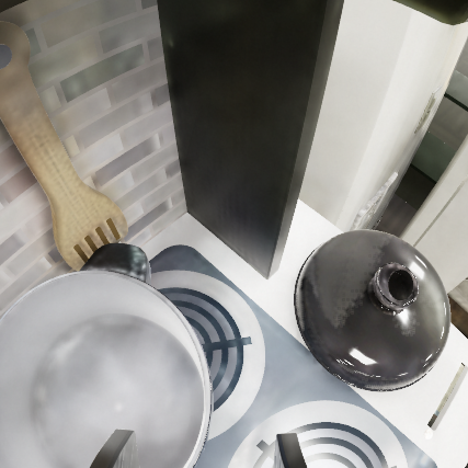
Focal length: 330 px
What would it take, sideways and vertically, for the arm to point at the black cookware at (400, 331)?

right by 113 mm, up by 25 mm

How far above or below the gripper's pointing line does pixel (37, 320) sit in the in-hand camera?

up by 34 mm

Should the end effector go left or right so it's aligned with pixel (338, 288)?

right

